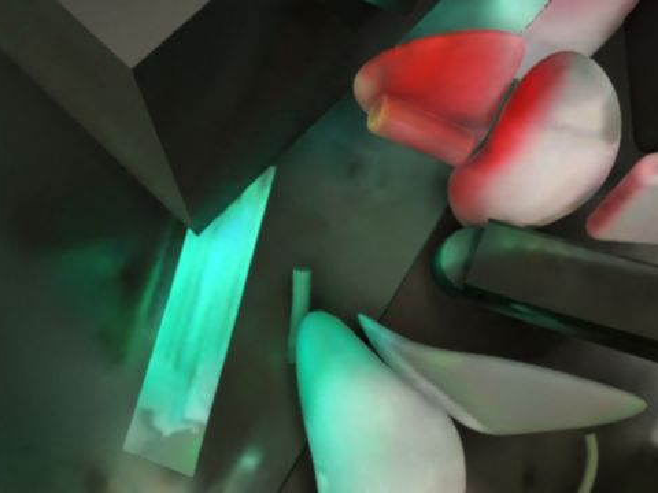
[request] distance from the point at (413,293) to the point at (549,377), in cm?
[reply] ~6.5 centimetres
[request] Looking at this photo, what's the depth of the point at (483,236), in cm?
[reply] I'd estimate 22.1 centimetres.
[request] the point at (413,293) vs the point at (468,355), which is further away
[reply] I'd go with the point at (413,293).
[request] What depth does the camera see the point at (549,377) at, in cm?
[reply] About 19.3 centimetres from the camera.
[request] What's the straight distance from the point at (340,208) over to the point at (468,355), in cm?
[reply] I'd say 6.8 centimetres.
